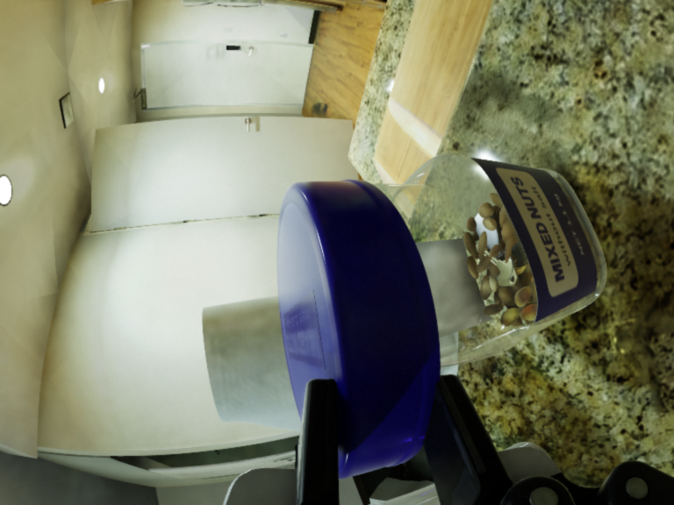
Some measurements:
Q: What's the depth of the spot at pixel [592, 324] in this frame? I need it in centimeters.
A: I'd say 18.1 cm.
Q: Which is nearer to us in this shot, the spot at pixel [349, 245] or the spot at pixel [619, 71]?
A: The spot at pixel [349, 245], by the look of it.
Q: What is the depth value of the spot at pixel [412, 290]? I need it in centimeters.
A: I'd say 6.8 cm.
Q: Between the spot at pixel [412, 290] and the spot at pixel [619, 71], what's the distance? I need it in centimeters.
A: It's about 24.5 cm.
